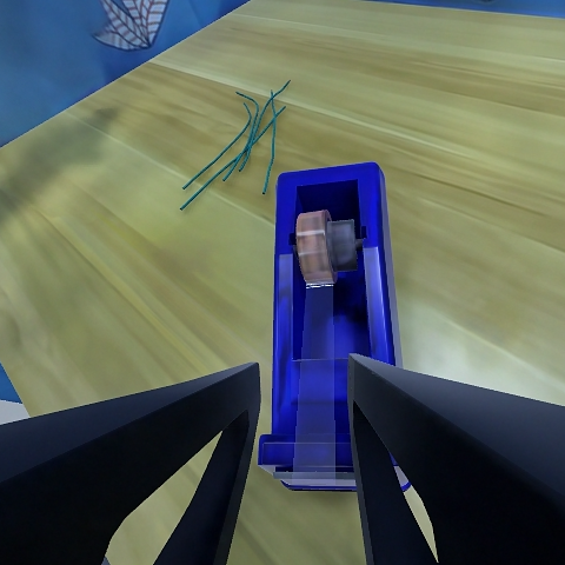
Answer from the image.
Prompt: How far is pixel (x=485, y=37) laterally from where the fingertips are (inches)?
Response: Right by 7.5 in.

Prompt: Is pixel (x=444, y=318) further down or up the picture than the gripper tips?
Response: Up.

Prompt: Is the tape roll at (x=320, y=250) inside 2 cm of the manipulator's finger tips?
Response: Nope.

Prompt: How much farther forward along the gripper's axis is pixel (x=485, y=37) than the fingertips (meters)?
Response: 0.312 m.

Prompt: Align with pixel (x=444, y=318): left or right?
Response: Right.

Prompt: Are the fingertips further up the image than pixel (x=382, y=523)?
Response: Yep.

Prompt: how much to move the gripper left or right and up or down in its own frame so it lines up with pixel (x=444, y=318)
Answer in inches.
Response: Right by 3.0 in, down by 0.5 in.

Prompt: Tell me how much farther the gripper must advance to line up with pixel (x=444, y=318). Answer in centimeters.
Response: 8.7 cm.

